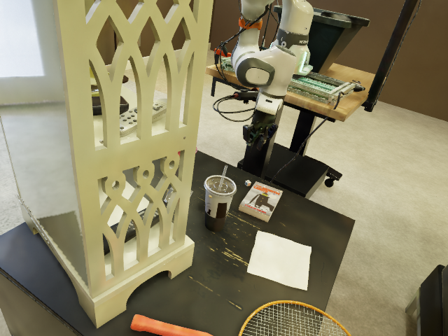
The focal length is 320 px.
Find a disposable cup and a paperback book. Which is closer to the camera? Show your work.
Disposable cup: pixel (218, 215), depth ≈ 90.9 cm
Paperback book: pixel (262, 200), depth ≈ 108.2 cm
Compare the depths: 90.9 < 108.2
Closer to the camera: disposable cup
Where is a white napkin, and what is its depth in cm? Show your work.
Position in the image: (285, 253)
Endpoints: (252, 250), (308, 269)
Size in pixels = √((308 − 252)² + (269 − 250)²) = 59 px
Real size ≈ 16.4 cm
Depth = focal length × real size ÷ size in pixels = 320 × 16.4 ÷ 59 = 88.9 cm
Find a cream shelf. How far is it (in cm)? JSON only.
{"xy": [66, 180], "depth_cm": 51.3}
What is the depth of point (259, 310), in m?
0.746
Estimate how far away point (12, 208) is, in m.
1.427
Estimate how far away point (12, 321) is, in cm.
91.1
